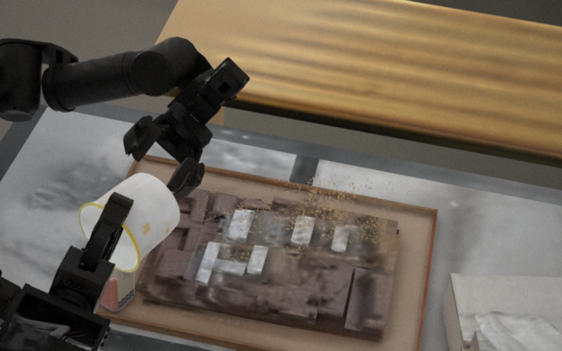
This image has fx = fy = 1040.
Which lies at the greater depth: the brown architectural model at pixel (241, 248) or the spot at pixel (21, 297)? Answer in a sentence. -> The brown architectural model at pixel (241, 248) is the more distant one.
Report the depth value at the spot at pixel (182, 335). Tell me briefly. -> 1.77 m or so.
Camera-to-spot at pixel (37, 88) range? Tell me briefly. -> It's roughly 1.74 m from the lens.
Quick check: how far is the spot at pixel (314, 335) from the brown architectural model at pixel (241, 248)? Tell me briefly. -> It comes to 0.21 m.
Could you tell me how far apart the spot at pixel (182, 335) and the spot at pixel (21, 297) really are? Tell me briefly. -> Somewhere around 0.71 m.
